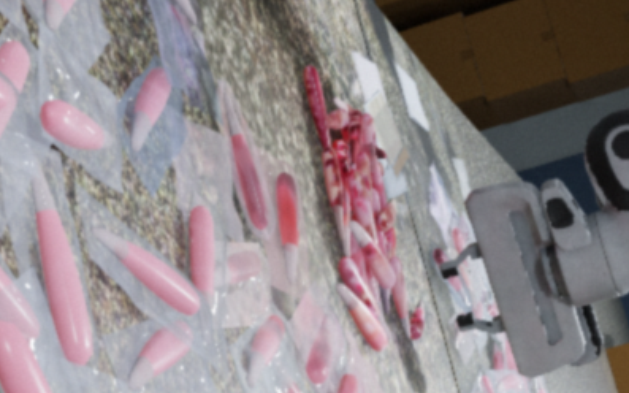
Of the two, point column 444, row 186 and the filled bag near column 263, row 219, which is closest to the camera?
filled bag near column 263, row 219
Please report the distance between the lens and point column 488, row 227. Report lengths in m. Leave out the unit.
1.39
I'd like the distance from the camera to point column 412, row 151. Report lengths in m. Leave out the unit.
1.77
Work out how far point column 571, row 352 is from the camera's viewpoint. Report lengths in m. Leave out the unit.
1.39
quick check: point column 94, row 305 or point column 285, row 127 closer to cam?
point column 94, row 305
